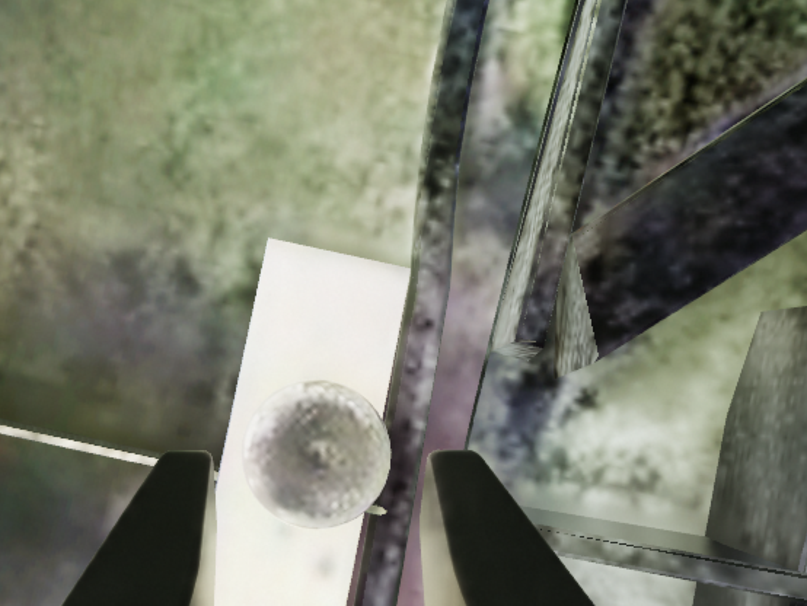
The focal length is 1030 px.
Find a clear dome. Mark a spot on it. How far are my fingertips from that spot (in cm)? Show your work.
Where the fingertips would meet: pixel (318, 490), depth ≈ 9.0 cm
Clear dome: pixel (338, 456), depth ≈ 10.5 cm
Ahead = object depth − fingertip depth = 10.5 − 9.0 = 1.5 cm
Right of the fingertips ≈ 0.2 cm
Down from the fingertips ≈ -0.1 cm
Straight-line distance = √(ahead² + right² + down²) = √(1.5² + 0.2² + (-0.1)²) = 1.5 cm
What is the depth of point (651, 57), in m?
0.117
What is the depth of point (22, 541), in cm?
12.2
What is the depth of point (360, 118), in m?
0.117
